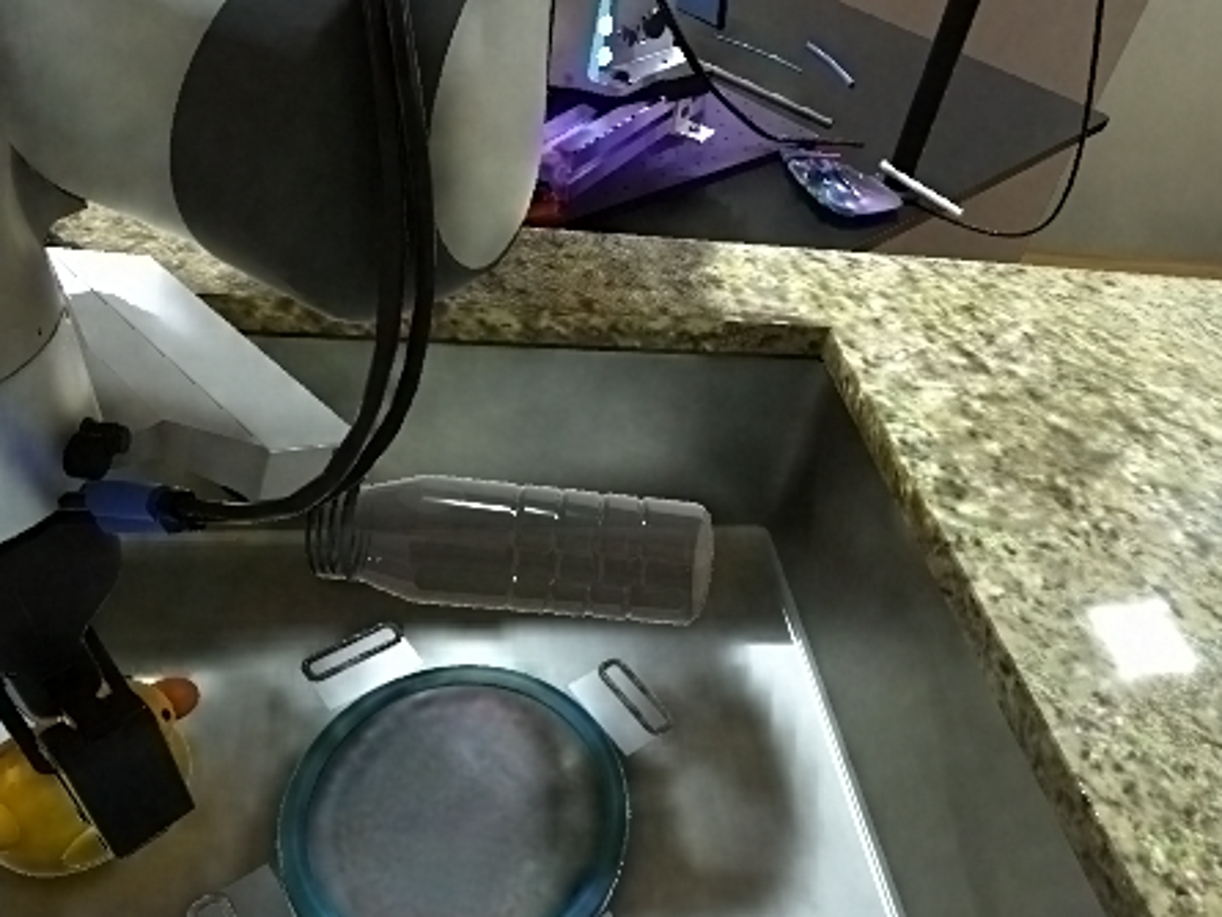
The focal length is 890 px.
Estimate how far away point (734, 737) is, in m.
0.464
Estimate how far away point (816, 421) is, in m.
0.498
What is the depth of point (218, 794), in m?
0.394
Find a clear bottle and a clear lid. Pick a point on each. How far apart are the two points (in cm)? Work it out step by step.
Clear bottle: pixel (462, 550), depth ≈ 44.7 cm
Clear lid: pixel (391, 849), depth ≈ 37.6 cm
Difference across the image ≈ 12.3 cm
Depth difference = 44.7 − 37.6 = 7.1 cm
Total distance = √(difference across the image² + depth difference²) = √(12.3² + 7.1²) = 14.2 cm
